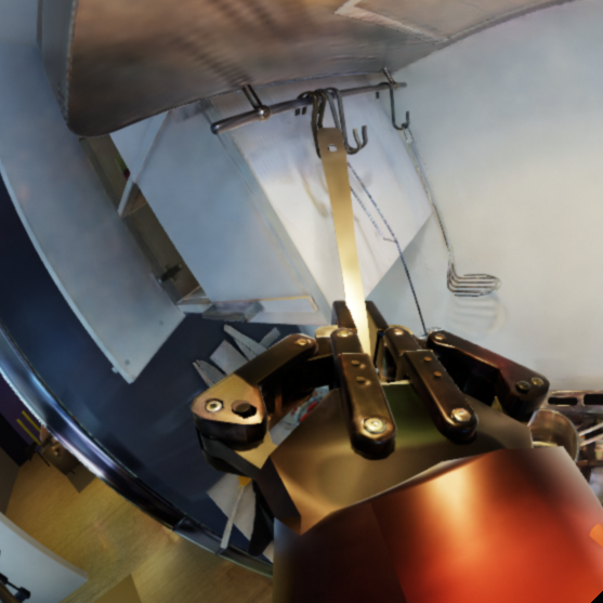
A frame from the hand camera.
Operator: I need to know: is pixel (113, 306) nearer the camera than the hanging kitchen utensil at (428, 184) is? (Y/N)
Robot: N
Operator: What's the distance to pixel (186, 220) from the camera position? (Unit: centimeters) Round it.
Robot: 43 centimeters
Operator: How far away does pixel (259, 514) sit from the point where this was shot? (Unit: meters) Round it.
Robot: 0.64 meters
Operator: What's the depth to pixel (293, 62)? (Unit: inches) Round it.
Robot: 7 inches
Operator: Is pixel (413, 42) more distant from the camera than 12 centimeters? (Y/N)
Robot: Y
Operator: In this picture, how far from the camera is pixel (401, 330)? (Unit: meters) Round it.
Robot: 0.12 meters
